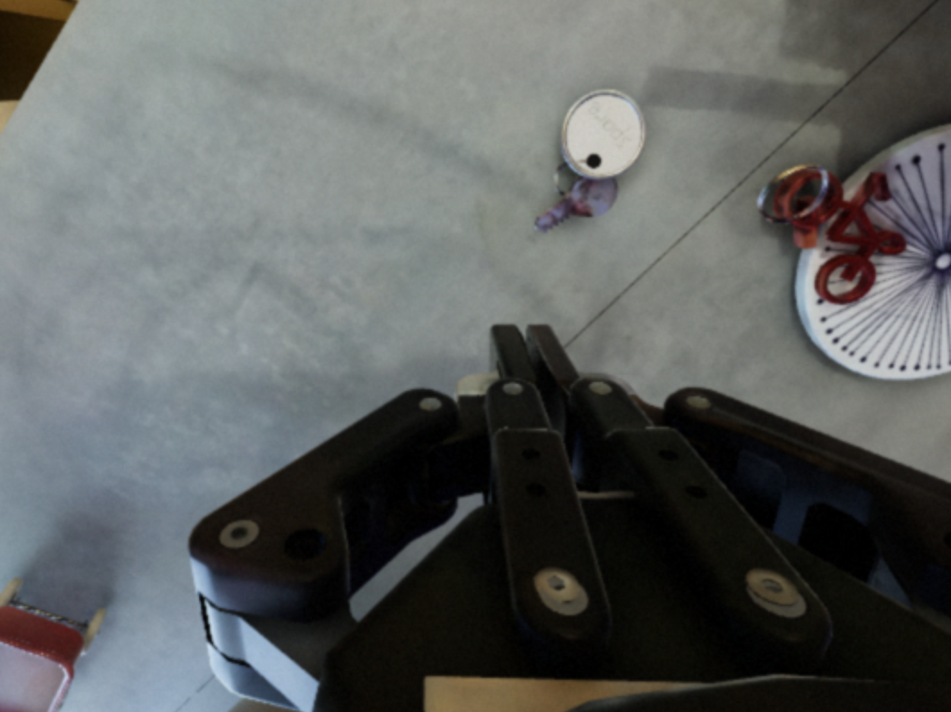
- jaw alignment to the key near (x=596, y=137) (mm; positive means right and up): +34, +57
- fingers-to-red trolley near (x=15, y=682) vertical offset, gripper frame (mm; use signs: + is up): -199
- forward distance from the jaw tips along the approach axis to pixel (x=246, y=119) (mm): 66
- the small red trinket near (x=874, y=182) relative to gripper (mm; positive means right and up and forward): +134, +42, +59
- fingertip approach distance the red trolley near (x=15, y=682) (mm): 40
